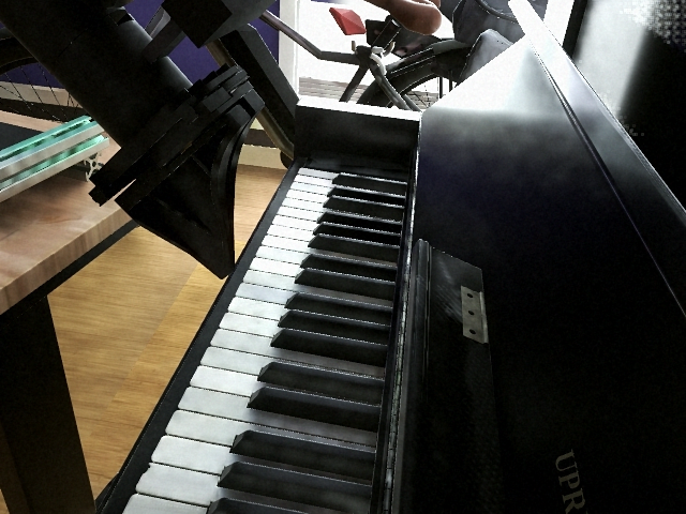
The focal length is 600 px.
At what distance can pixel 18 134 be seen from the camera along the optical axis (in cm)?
77.2

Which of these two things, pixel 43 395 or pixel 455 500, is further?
pixel 43 395

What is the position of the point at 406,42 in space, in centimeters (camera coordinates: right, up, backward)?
(18.7, 63.1, -176.3)

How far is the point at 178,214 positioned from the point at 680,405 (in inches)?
11.22

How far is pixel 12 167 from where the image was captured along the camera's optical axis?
26.52 inches

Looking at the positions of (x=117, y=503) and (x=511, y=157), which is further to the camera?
(x=511, y=157)

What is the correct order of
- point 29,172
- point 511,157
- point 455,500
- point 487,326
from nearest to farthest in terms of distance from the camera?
point 455,500, point 487,326, point 511,157, point 29,172

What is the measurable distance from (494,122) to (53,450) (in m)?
0.698

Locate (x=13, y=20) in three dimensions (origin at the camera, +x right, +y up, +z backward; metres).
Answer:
(-0.175, 0.125, -0.319)

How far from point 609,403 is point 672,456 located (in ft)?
0.126

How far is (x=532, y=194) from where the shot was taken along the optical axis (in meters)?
0.435

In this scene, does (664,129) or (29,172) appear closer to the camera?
(664,129)

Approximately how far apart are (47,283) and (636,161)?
0.652 meters

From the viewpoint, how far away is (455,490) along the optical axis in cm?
24.6

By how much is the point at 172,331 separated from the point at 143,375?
0.175m

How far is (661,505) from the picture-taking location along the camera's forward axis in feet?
0.679

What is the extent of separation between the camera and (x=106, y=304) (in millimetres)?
1707

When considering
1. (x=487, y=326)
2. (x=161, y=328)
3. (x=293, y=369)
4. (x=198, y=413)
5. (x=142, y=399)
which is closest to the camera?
(x=487, y=326)

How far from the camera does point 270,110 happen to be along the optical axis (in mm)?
1773

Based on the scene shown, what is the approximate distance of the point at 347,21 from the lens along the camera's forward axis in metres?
1.610

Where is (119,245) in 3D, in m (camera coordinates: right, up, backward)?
(-0.733, 0.037, -1.971)

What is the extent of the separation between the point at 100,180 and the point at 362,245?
32.6cm

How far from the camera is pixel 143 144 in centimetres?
32.9
